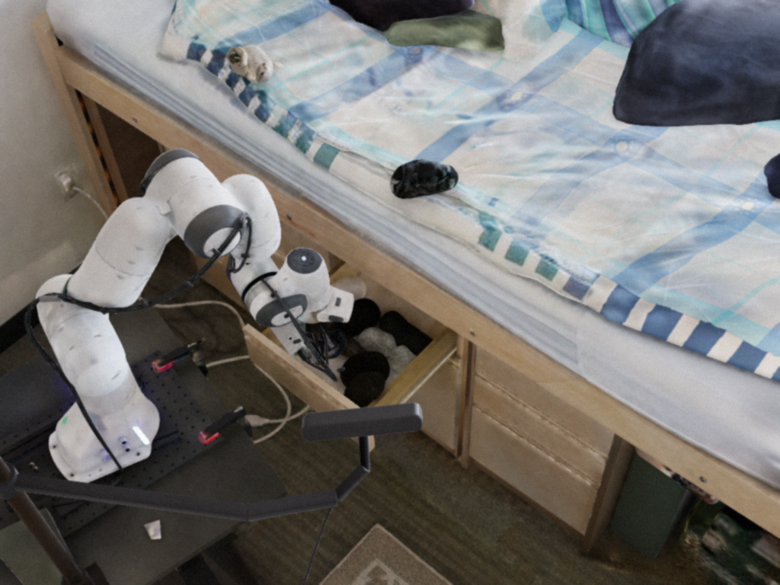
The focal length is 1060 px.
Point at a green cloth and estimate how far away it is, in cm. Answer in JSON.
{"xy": [484, 33], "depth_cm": 230.8}
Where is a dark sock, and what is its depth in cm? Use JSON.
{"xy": [408, 181], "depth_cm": 202.5}
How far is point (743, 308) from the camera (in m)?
1.862
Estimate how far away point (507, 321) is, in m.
2.023
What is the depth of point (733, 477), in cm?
189.2
